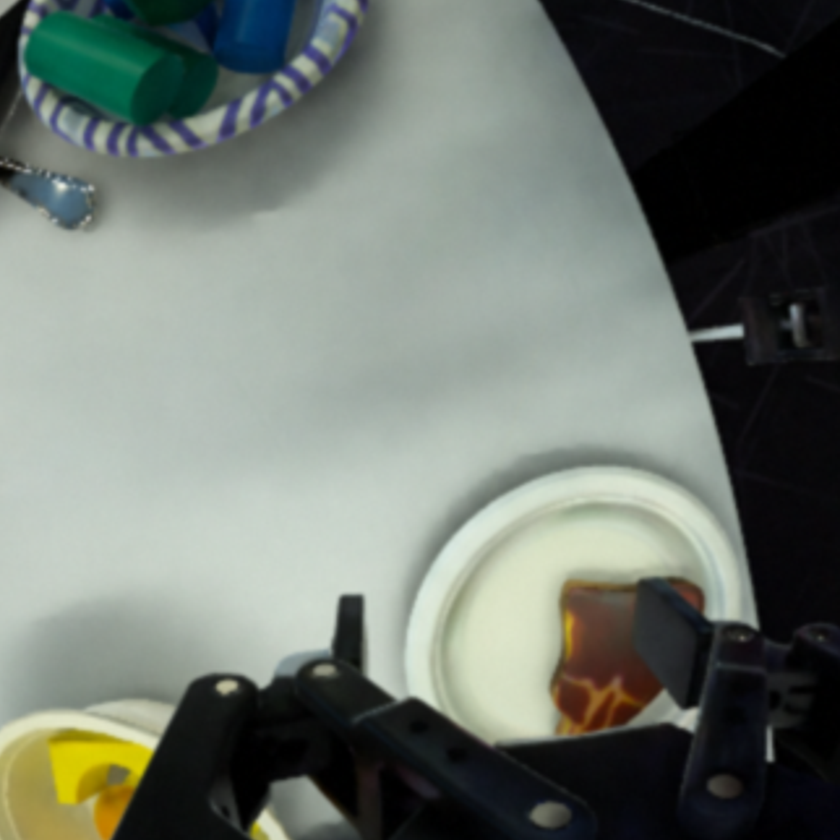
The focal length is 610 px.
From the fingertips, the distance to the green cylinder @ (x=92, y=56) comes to 0.227 m.
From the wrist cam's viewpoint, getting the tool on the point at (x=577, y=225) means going up.
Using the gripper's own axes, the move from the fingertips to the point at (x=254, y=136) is 0.086 m to the left, 0.161 m up and 0.090 m forward.
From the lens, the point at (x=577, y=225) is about 0.230 m away.
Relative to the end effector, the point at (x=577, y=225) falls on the right.
